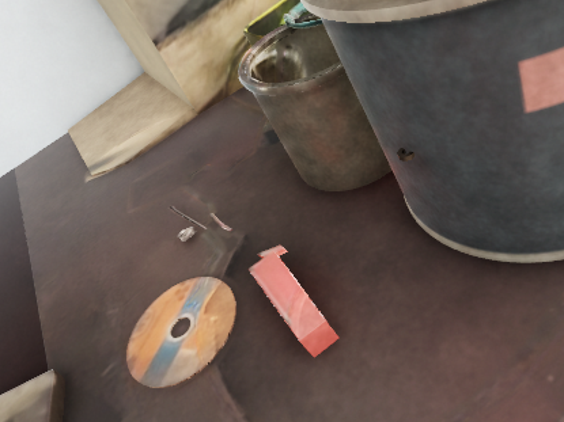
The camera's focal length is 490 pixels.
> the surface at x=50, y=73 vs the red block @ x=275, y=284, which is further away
The surface at x=50, y=73.
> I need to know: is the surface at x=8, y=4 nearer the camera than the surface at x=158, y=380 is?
No.
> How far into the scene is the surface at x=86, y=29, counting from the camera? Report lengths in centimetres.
72.8 centimetres.
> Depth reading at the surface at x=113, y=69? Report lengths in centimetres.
77.0 centimetres.
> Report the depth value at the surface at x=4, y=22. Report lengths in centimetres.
67.9 centimetres.
